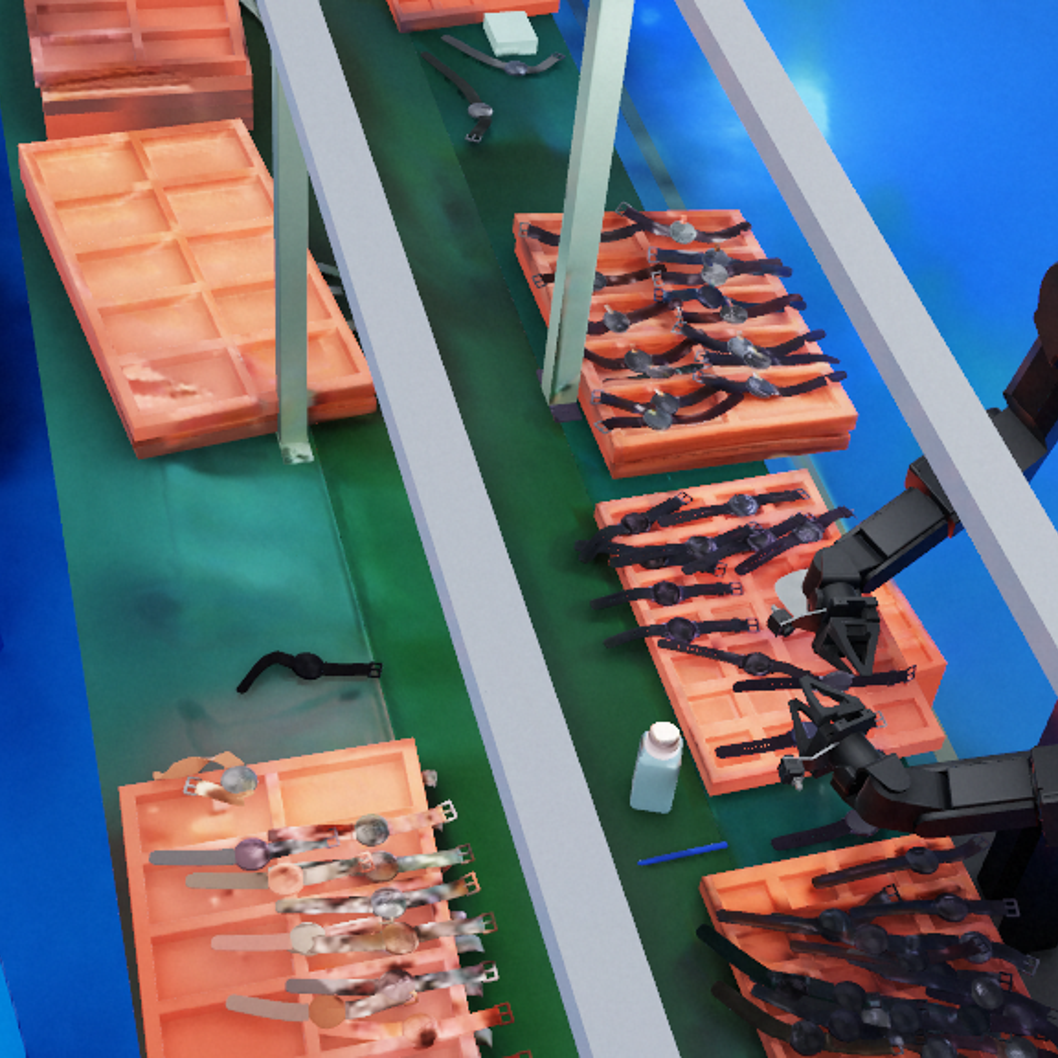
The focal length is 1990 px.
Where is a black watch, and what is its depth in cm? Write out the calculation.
Pixel: (948, 913)
Opposite edges: (850, 907), (1017, 907)
Span in pixels = 1017 - 850 = 167 px
True span: about 21.6 cm
Distance = focal length * true span / span in pixels = 1990 * 21.6 / 167 = 257.4 cm
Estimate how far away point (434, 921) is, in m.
2.383
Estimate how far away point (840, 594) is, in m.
2.646
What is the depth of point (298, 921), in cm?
235.2
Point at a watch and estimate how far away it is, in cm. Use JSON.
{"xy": [248, 858], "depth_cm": 239.6}
